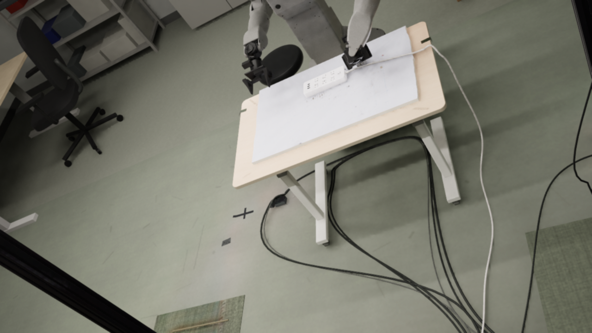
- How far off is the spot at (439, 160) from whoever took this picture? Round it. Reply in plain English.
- The distance between the lens and the spot at (439, 160) is 2.7m.
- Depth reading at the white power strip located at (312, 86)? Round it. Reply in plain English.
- The camera's distance to the white power strip located at (312, 86) comes out to 2.7m.
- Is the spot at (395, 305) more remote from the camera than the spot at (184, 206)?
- No.
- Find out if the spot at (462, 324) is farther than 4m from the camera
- No.
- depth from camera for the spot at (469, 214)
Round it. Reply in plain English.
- The distance between the lens and the spot at (469, 214) is 2.7m.
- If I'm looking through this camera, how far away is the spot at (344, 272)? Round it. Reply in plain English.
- The z-distance from the camera to the spot at (344, 272) is 2.9m.
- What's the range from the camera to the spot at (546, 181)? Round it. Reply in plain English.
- The camera sees the spot at (546, 181) at a depth of 2.6m.
